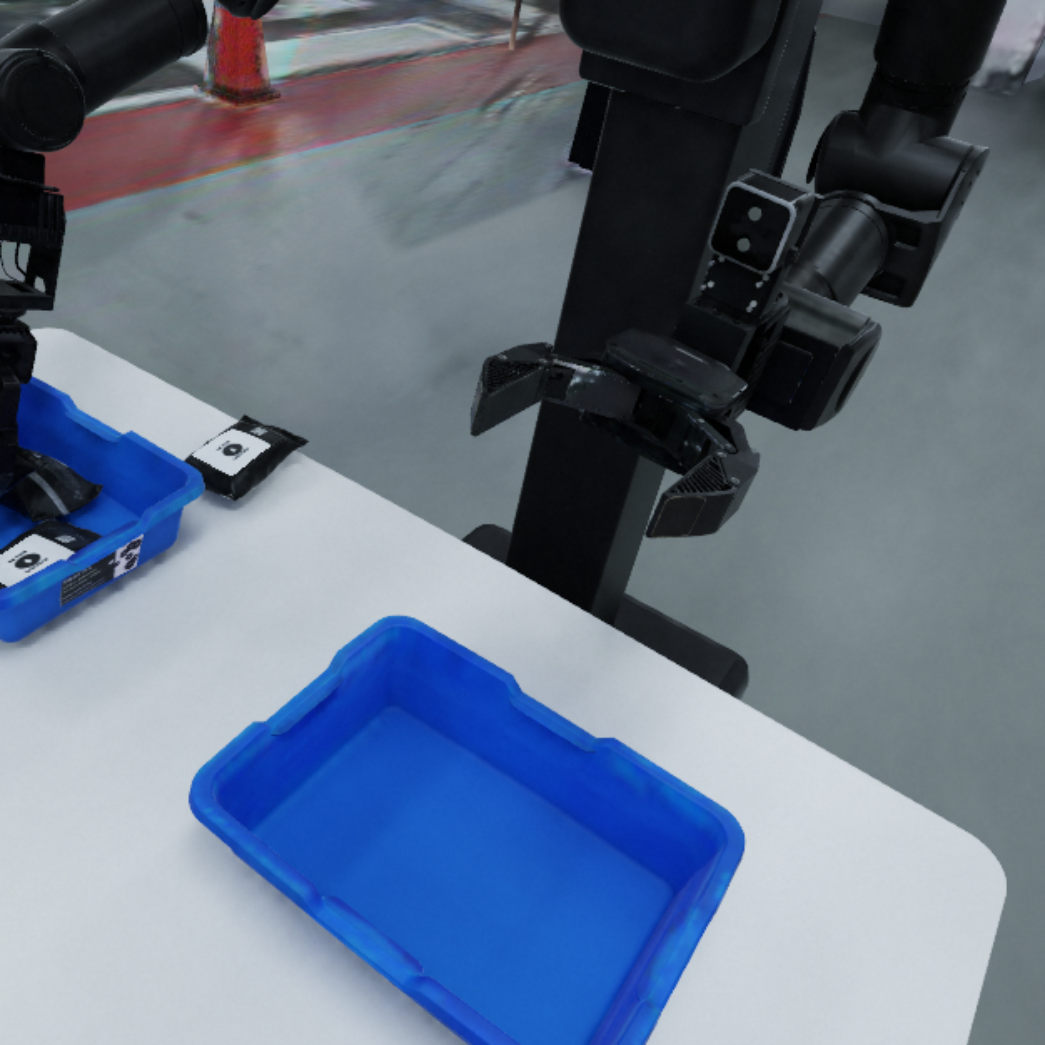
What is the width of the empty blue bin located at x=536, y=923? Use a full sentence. The estimated width of the empty blue bin located at x=536, y=923 is 319 millimetres.
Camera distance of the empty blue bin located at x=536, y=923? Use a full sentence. The range from the camera to the empty blue bin located at x=536, y=923 is 662 millimetres.
